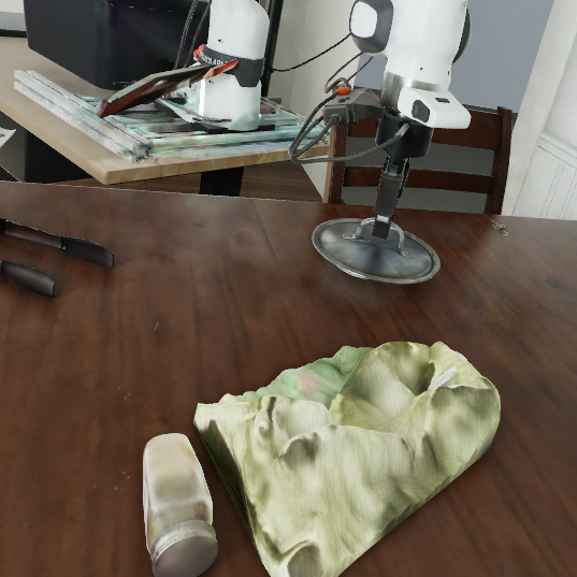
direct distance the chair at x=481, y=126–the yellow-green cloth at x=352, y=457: 893 millimeters
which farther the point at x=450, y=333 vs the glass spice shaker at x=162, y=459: the point at x=450, y=333
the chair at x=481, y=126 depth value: 1179 millimeters
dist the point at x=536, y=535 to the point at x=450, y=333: 296 millimeters
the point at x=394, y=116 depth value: 772 millimeters
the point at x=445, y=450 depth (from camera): 570 millimeters
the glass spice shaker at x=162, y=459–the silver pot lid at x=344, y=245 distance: 441 millimeters
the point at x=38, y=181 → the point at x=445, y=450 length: 1242 millimeters
